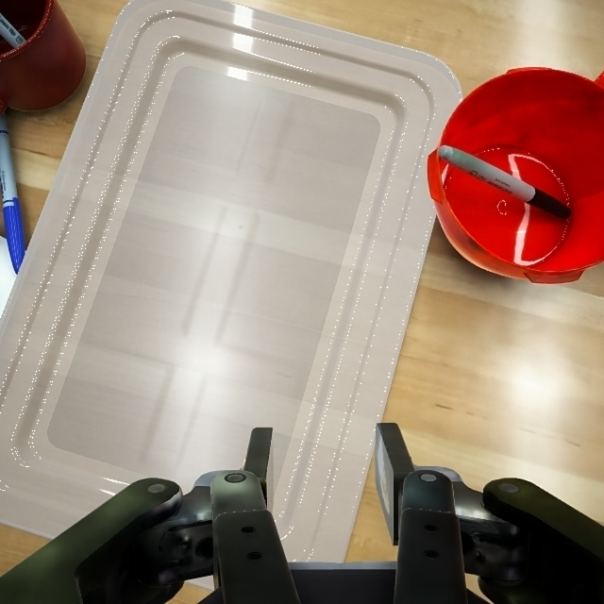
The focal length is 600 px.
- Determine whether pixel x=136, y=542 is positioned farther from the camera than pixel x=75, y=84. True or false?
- False
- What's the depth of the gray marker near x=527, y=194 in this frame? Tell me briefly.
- Estimated at 41.2cm.
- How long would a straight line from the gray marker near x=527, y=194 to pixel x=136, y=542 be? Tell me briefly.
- Somewhere around 35.8cm.
